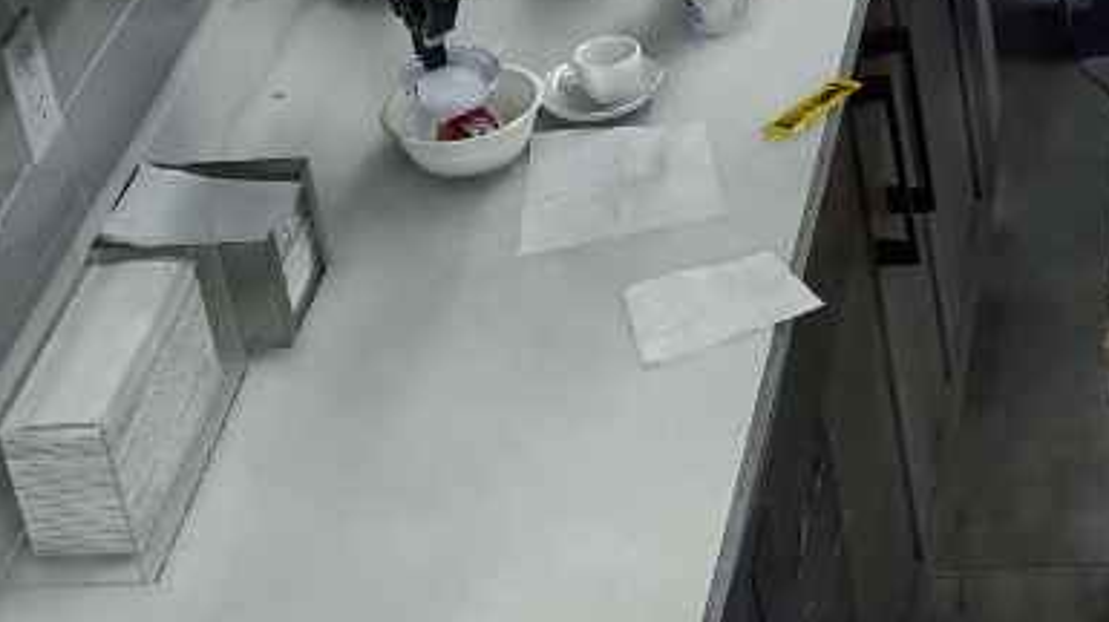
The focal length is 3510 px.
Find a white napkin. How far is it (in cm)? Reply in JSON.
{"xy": [566, 171], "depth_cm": 323.7}
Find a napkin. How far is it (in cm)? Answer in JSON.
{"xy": [730, 303], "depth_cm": 298.6}
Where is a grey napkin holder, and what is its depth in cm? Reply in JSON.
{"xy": [263, 277], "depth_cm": 301.7}
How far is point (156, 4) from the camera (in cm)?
330.2
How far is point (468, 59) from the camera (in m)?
3.274
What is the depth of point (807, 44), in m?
3.373
